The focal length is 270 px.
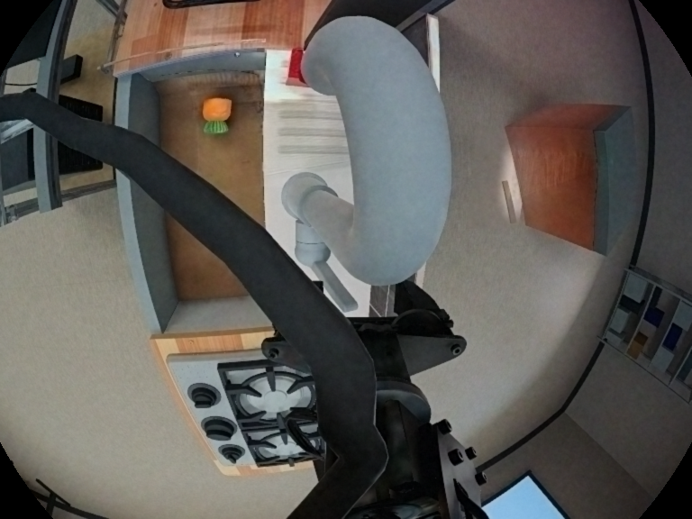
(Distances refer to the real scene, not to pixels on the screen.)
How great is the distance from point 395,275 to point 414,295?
7.8cm

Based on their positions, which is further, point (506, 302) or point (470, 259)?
point (506, 302)

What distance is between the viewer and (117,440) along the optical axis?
2.866 feet

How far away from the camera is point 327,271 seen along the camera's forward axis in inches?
8.75

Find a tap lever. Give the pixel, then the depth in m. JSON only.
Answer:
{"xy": [315, 252], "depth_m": 0.231}

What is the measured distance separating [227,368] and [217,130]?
29.2 cm

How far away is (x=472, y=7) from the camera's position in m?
0.674

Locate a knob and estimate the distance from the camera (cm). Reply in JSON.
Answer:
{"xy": [224, 433], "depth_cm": 31.4}

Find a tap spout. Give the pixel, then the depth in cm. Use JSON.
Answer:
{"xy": [356, 51], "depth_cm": 5.1}

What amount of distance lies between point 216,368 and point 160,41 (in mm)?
381

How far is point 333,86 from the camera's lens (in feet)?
0.198

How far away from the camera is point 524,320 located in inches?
55.96

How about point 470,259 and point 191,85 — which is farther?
point 470,259

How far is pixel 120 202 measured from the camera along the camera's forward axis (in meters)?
0.216

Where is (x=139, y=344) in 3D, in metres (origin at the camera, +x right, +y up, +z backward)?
(-0.779, -0.321, -0.771)

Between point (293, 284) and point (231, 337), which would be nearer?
point (293, 284)

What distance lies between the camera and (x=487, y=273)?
1145 millimetres

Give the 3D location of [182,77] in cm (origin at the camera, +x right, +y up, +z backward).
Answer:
(-20.2, 22.5, -23.7)

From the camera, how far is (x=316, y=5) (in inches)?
7.63

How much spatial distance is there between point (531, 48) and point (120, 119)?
1.569 meters

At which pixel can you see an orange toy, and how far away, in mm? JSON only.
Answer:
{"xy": [212, 105], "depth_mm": 260}
